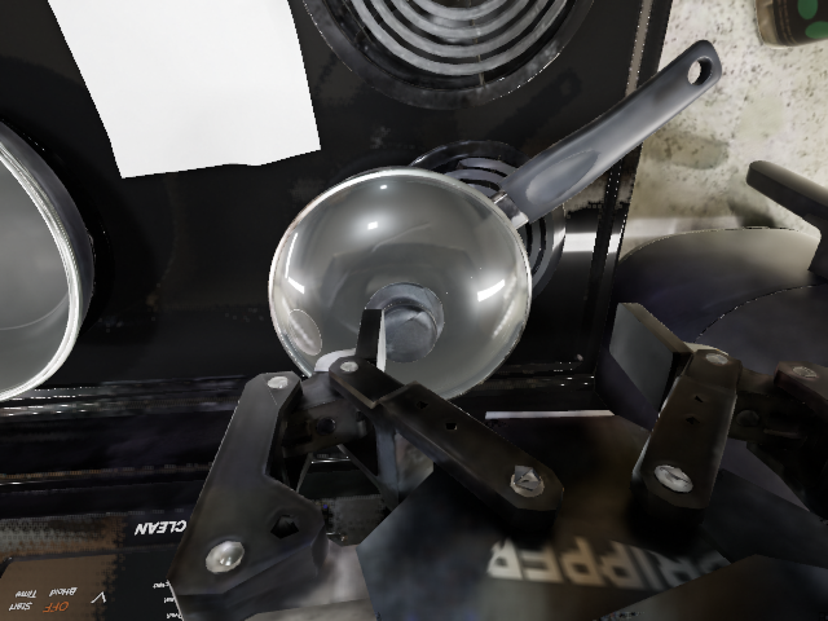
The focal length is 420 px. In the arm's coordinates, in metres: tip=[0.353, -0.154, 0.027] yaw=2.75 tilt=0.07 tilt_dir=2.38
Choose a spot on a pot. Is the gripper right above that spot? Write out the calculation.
Pot: at (531, 202)
Where the gripper would land: (451, 236)
Error right in the image ≈ 0.059 m
Error up in the image ≈ 0.015 m
Image right, in the arm's axes = (cos(yaw), sin(yaw)) = (cos(2.75), sin(2.75)) = (-0.924, 0.382)
Image up, in the arm's axes = (-sin(yaw), cos(yaw)) = (-0.382, -0.924)
Move = error right × image right + error up × image up = 0.059 × (-0.924, 0.382) + 0.015 × (-0.382, -0.924) = (-0.060, 0.009) m
Goal = tip + move = (0.353, -0.154) + (-0.060, 0.009) = (0.293, -0.145) m
Length of the move = √((-0.060)² + 0.009²) = 0.061 m
Lined up (within 0.02 m)? 0.061 ≥ 0.02, so no
